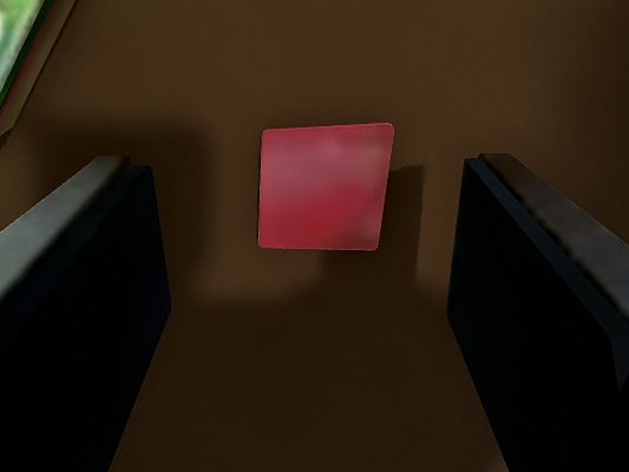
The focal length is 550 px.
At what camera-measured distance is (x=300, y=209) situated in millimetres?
98

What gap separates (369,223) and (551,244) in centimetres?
5.2

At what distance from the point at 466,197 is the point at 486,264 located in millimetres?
11

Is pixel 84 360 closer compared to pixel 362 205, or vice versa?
pixel 84 360

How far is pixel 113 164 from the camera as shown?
69 millimetres

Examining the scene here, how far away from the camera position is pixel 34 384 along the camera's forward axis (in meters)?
0.04

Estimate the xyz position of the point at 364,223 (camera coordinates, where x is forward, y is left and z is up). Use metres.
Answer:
(0.099, -0.009, 0.002)

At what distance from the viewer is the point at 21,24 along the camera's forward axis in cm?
8.3

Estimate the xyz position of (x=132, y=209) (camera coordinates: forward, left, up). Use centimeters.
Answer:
(6.4, 2.1, 0.3)

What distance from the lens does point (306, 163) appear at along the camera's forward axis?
0.09m

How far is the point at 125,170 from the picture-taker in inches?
2.71

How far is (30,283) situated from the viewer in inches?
1.75

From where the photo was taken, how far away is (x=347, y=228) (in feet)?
0.33

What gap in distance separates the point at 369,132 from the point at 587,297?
5.6 cm

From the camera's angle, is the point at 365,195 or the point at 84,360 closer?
the point at 84,360

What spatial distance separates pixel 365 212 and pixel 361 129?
0.050 feet
